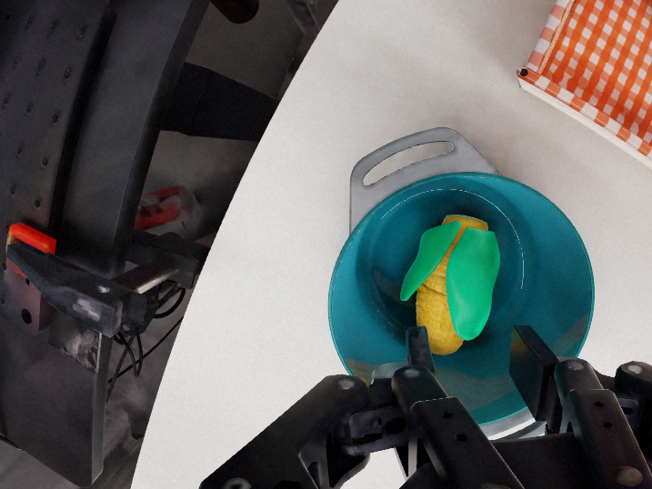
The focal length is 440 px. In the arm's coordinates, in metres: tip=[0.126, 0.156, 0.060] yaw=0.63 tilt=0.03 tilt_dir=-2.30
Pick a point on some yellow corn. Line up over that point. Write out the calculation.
Yellow corn: at (454, 311)
Where the gripper would land: (453, 306)
Gap right in the picture ≈ 0.000 m
Gap up in the picture ≈ -0.003 m
Picture right, in the arm's axes = (cos(yaw), sin(yaw)) = (cos(0.63), sin(0.63)) = (0.808, 0.589)
Picture up, in the arm's axes = (-sin(yaw), cos(yaw)) = (-0.589, 0.808)
Move = gap right × picture right + gap up × picture up = 0.000 × (0.808, 0.589) + (-0.003) × (-0.589, 0.808) = (0.002, -0.002) m
New position = tip + move = (0.126, 0.156) + (0.002, -0.002) = (0.128, 0.154) m
Length of the move = √(0.002² + (-0.002)²) = 0.003 m
Already lined up (within 0.02 m)? 0.003 < 0.02, so yes
